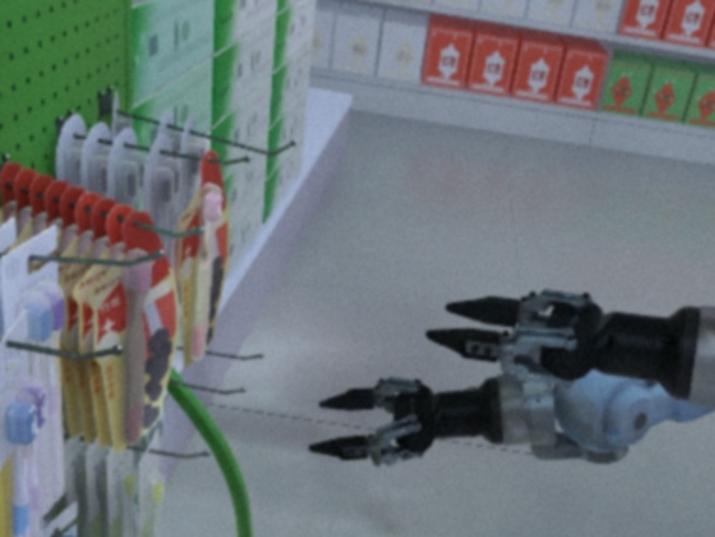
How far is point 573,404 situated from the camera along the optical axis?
82.2 centimetres

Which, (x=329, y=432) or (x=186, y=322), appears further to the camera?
(x=329, y=432)

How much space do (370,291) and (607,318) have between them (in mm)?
1672

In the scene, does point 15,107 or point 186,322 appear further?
point 186,322

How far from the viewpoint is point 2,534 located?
0.551 meters

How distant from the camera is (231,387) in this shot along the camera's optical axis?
1826 millimetres

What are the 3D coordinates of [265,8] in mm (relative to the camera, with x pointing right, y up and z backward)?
(-176, 505, -1693)

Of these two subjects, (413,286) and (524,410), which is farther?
(413,286)

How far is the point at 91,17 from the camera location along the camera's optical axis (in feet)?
2.801

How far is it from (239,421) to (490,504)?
530mm

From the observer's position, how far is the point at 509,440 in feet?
2.752

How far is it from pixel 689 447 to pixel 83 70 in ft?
4.904

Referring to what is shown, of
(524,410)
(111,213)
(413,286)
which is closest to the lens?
(111,213)

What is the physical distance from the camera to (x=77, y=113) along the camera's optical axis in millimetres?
857

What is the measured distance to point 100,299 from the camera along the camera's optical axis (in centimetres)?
69.8

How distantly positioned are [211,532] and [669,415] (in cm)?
87.6

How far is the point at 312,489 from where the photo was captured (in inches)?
61.60

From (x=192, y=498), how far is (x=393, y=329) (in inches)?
29.98

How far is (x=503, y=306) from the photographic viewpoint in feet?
2.234

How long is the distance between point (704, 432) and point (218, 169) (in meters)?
1.452

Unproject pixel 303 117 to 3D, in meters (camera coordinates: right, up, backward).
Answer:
(-0.140, 0.397, -2.274)

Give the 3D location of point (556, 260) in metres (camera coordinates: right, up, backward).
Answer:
(0.627, 0.026, -2.622)

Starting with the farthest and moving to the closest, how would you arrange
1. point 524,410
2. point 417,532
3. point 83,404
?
point 417,532 → point 524,410 → point 83,404
